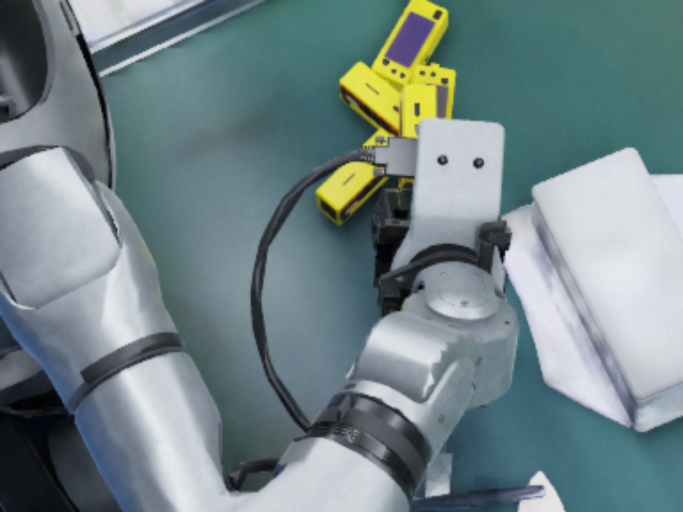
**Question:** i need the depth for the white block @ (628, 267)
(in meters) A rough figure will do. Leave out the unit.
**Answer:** 1.5

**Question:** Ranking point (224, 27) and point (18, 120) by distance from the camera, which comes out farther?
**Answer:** point (224, 27)

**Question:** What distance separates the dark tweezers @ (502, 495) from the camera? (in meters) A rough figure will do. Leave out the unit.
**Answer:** 1.5

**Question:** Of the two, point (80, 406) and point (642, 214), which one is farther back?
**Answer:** point (642, 214)

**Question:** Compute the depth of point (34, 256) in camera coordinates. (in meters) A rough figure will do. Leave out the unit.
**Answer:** 1.3

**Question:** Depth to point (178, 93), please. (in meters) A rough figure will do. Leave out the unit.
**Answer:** 1.6

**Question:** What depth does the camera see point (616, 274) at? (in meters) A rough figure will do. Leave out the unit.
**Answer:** 1.5

